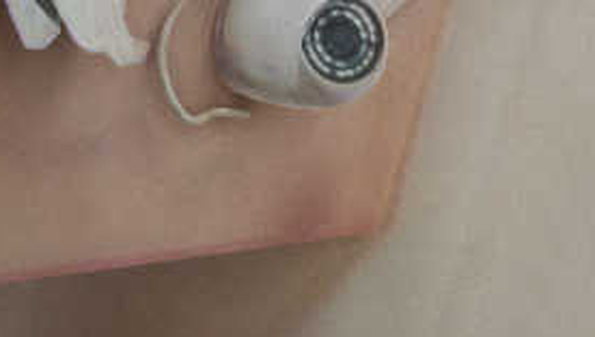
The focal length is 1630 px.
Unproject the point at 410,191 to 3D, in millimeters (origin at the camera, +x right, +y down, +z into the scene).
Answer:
(80, 16, 1145)

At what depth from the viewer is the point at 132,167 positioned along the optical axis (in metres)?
0.93

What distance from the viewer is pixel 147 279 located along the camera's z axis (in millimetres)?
1302

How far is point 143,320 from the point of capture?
1307 millimetres

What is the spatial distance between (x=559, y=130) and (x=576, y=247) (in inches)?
3.06

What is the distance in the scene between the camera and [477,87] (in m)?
1.11

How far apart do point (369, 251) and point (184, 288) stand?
0.18m

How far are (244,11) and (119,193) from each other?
124 mm

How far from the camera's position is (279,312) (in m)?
1.22

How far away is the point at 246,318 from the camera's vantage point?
4.073ft

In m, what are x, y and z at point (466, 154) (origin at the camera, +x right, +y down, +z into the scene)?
(0.116, -0.010, 1.115)

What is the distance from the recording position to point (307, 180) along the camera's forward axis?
106.6 centimetres

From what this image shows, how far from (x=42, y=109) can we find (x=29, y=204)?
5.4 centimetres

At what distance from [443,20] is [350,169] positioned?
0.12 m

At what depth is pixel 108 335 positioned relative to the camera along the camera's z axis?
4.366ft

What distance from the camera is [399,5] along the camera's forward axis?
1058mm

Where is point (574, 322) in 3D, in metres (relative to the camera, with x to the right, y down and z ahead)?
(0.183, 0.102, 1.070)
